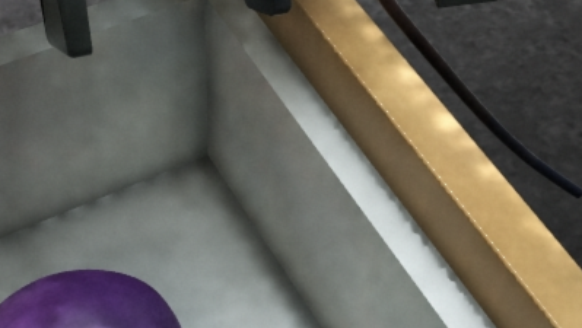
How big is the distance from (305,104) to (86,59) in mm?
84

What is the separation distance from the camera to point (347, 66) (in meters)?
0.377

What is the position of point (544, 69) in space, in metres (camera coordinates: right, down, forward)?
(0.331, -0.124, 1.541)

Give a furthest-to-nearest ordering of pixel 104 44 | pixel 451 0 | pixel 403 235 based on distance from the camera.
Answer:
pixel 451 0 > pixel 104 44 > pixel 403 235

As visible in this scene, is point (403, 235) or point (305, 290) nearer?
point (403, 235)

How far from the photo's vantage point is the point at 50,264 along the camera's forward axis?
1.539 feet

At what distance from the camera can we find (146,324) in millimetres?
387

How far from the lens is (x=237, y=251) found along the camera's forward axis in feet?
1.563

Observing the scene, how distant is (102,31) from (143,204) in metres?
0.093

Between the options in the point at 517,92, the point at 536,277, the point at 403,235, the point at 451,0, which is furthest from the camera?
the point at 517,92

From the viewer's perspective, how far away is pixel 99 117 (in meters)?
0.454

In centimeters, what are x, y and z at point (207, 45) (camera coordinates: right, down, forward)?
(-3.2, -4.5, 45.3)

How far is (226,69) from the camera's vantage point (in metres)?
0.443

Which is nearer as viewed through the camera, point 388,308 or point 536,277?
point 536,277

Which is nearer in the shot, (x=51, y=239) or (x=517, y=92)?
(x=51, y=239)

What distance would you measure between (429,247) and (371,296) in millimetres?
38

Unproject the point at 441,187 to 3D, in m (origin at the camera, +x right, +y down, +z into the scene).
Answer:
(0.044, 0.007, 0.349)

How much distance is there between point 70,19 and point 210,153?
177mm

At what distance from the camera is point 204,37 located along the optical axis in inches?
17.77

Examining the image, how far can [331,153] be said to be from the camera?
390 mm

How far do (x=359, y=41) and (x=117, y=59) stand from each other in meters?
0.100

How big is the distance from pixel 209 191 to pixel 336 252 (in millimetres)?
99

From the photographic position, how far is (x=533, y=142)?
1462 millimetres
